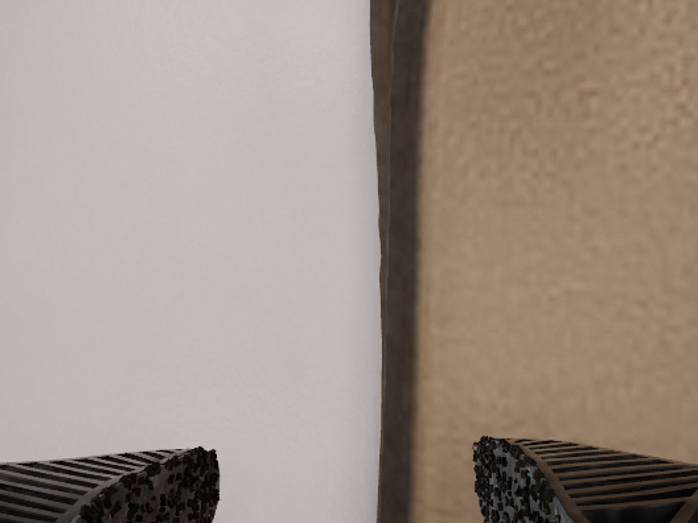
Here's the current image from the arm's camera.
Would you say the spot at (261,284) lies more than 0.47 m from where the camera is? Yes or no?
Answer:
No
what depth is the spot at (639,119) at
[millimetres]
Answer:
Approx. 193 mm
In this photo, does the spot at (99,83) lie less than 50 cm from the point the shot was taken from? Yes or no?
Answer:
Yes
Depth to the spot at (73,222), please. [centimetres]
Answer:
Approx. 28.4 cm
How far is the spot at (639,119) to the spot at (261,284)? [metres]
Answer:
Approx. 0.108 m
